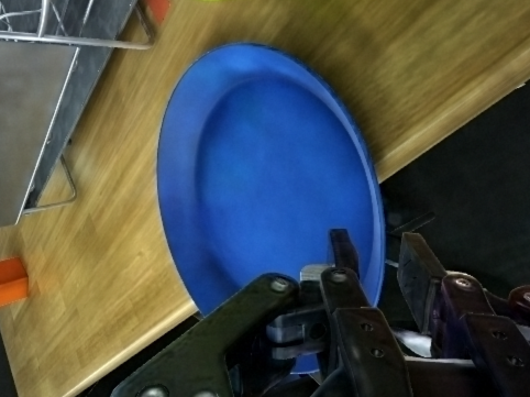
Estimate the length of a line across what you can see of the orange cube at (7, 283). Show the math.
Physical size ≈ 7.0 cm
Edges: (0, 260), (13, 301)
Size in pixels = √((13 - 0)² + (301 - 260)²) = 43 px
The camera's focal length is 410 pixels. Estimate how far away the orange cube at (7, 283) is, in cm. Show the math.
Depth = focal length · physical size / size in pixels = 410 · 7.0 / 43 = 66.7 cm
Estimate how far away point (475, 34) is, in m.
0.158
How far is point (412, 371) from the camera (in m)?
0.091
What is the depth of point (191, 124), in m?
0.278
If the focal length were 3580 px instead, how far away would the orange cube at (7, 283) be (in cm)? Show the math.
Depth = focal length · physical size / size in pixels = 3580 · 7.0 / 43 = 582.8 cm
